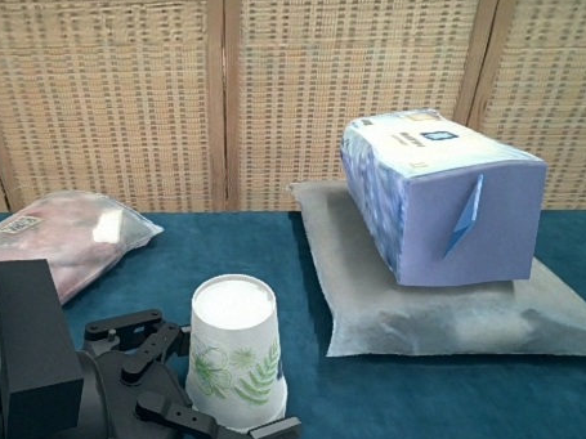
Query: Calculate the distance from the grey frosted bag at (398, 309) to pixel (356, 53). Say it as you would aloud.
Result: five hundred ninety-three millimetres
Query: farther from camera: pixel (582, 18) than the grey frosted bag at (398, 309)? Yes or no?
Result: yes
Query: Pixel (479, 76) vs pixel (251, 258), which is nearer the lens?
Result: pixel (251, 258)
Query: Say which is nearer to the lens: pixel (84, 97) or pixel (312, 366).
Result: pixel (312, 366)
Query: I need to know if pixel (356, 53) is closer than 1000 millimetres to the camera. Yes or no?
Result: yes
Query: If I'm looking through this camera, how far away is pixel (540, 44)? Say it as you would aloud.
Result: eight hundred forty-four millimetres
Query: Pixel (312, 366) to pixel (582, 18), how far? Say it as you would aloud.
Result: eight hundred forty-six millimetres
